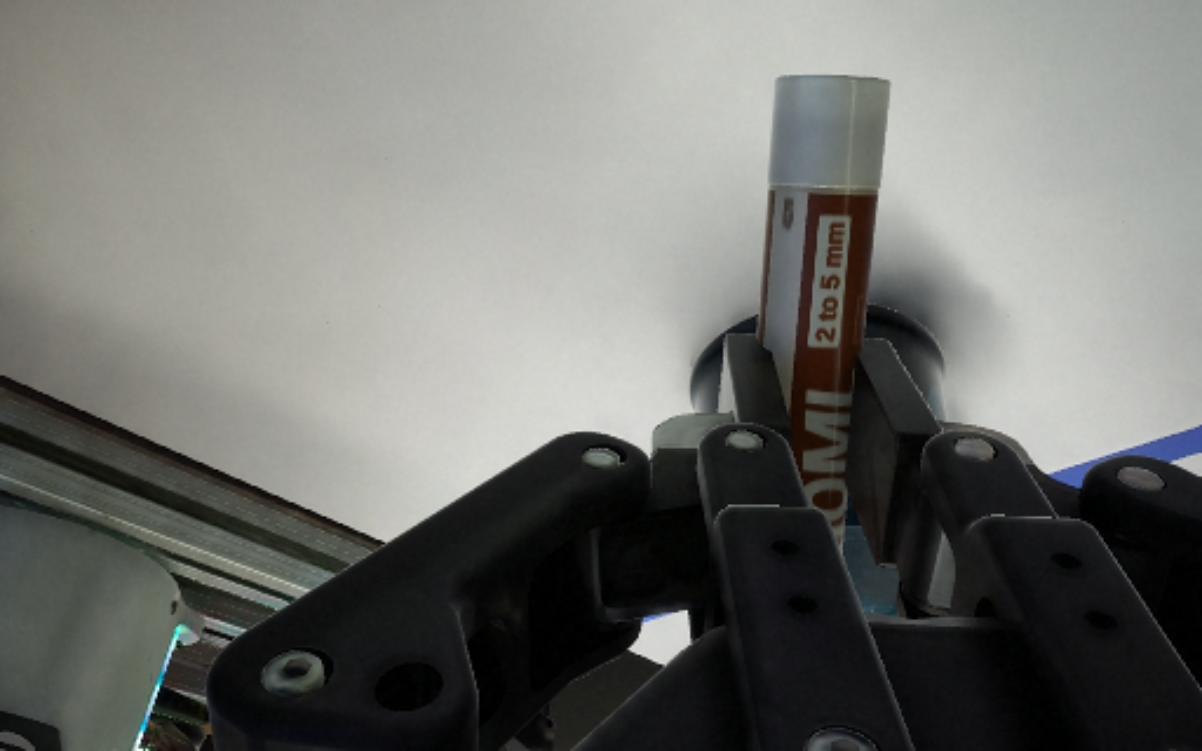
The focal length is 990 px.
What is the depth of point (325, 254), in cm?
36.2
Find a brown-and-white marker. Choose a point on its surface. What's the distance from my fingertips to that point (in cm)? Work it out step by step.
Where the fingertips would meet: at (799, 390), depth ≈ 17.2 cm
Brown-and-white marker: at (820, 303), depth ≈ 15.5 cm
Forward = object depth - fingertip depth = 15.5 - 17.2 = -1.7 cm
Right of the fingertips ≈ 0.0 cm
Down from the fingertips ≈ -1.4 cm
Total distance = √(forward² + right² + down²) = √((-1.7)² + 0.0² + (-1.4)²) = 2.2 cm
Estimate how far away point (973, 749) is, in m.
0.082
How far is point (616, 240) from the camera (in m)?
0.352
